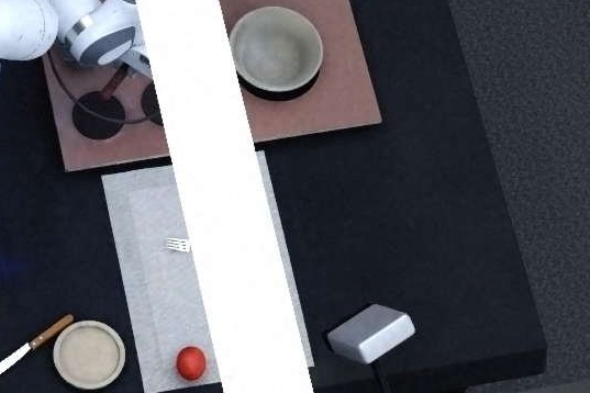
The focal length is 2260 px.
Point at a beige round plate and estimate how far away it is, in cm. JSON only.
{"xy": [88, 356], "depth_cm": 404.9}
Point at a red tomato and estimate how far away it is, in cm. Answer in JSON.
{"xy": [186, 366], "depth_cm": 402.1}
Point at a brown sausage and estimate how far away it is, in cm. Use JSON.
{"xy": [107, 89], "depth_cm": 411.4}
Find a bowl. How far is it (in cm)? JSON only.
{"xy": [275, 54], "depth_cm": 435.9}
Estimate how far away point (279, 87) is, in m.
4.248
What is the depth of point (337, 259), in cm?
419.6
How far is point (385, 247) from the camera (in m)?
4.218
